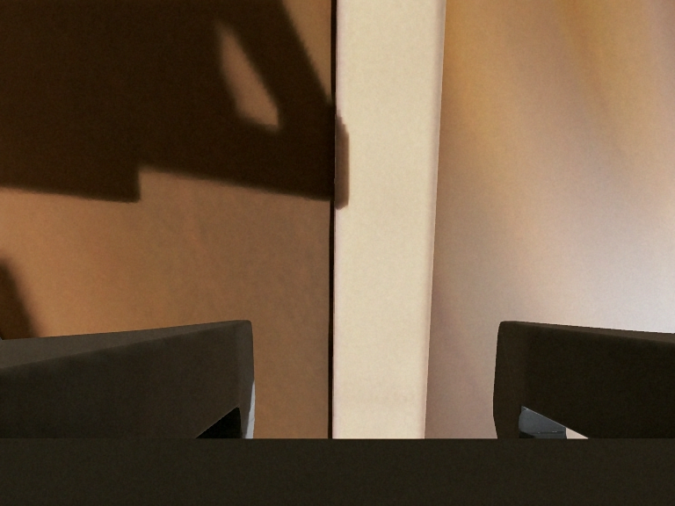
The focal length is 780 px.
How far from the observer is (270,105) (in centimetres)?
13.9

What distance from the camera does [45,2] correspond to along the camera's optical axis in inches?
5.25

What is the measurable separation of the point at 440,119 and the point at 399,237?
23 mm

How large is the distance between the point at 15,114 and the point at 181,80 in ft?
0.10

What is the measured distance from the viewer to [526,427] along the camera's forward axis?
95mm

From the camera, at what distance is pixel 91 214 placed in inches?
5.69

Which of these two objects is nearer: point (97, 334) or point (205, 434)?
point (97, 334)

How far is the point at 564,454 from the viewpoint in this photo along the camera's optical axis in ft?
0.09

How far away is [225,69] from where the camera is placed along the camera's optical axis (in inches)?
5.39

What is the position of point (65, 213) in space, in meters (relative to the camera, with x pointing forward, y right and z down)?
(0.144, -0.050, -0.007)

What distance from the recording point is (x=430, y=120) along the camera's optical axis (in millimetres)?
138

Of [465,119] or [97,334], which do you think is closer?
[97,334]

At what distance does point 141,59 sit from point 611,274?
0.10 metres

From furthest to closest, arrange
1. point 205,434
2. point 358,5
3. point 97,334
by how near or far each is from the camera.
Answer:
point 358,5 → point 205,434 → point 97,334

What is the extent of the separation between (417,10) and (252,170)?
0.04 m

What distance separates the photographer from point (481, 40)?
13.6cm

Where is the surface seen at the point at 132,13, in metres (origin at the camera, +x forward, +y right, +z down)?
(0.134, -0.035, -0.041)

